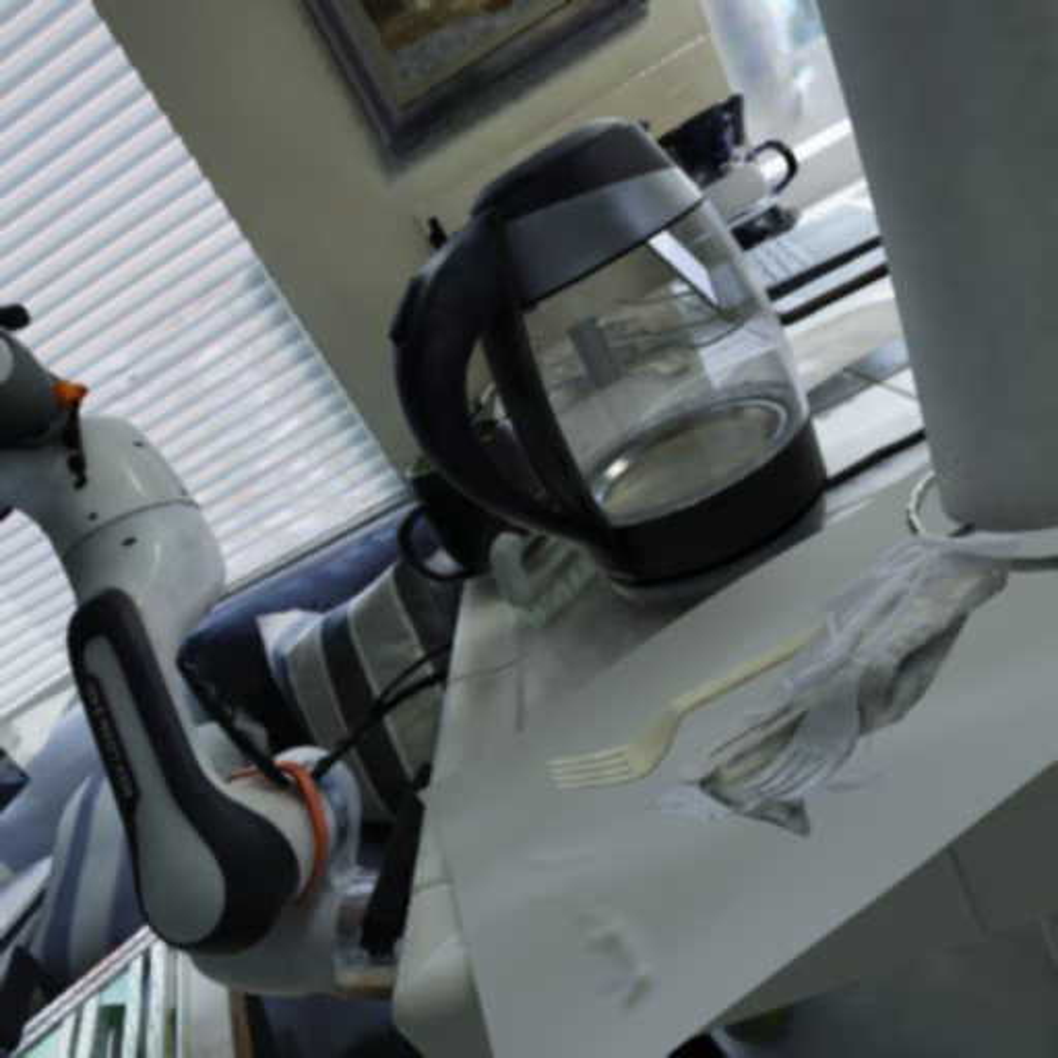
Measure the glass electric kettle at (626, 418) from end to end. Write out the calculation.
Physical size ≈ 23.0 cm
Opposite edges: (477, 194), (726, 568)
Size in the image = √((726 − 477)² + (568 − 194)²) = 449 px
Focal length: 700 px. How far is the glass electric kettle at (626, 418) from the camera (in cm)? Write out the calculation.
Distance from the camera = focal length × physical size ÷ size in the image = 700 × 23.0 ÷ 449 = 35.9 cm
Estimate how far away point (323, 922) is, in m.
0.509
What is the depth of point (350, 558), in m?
1.411
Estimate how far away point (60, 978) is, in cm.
111.6
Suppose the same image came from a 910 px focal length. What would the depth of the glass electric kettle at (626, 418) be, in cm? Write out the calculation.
Distance from the camera = focal length × physical size ÷ size in the image = 910 × 23.0 ÷ 449 = 46.6 cm
